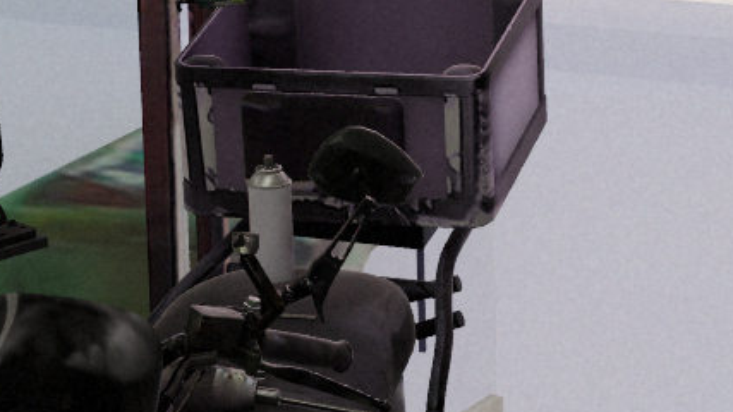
Camera distance of the spot at pixel <237, 333>? Roughly is fine.
Answer:
Approx. 3.7 metres.
Estimate the true distance between the spot at pixel <237, 333> and the spot at pixel <349, 143>. Roughly is fine.
Answer:
Approx. 0.2 metres.
what is distance of the spot at pixel <387, 102> to the camera
Roughly is fine.
Answer:
Approx. 4.5 metres.
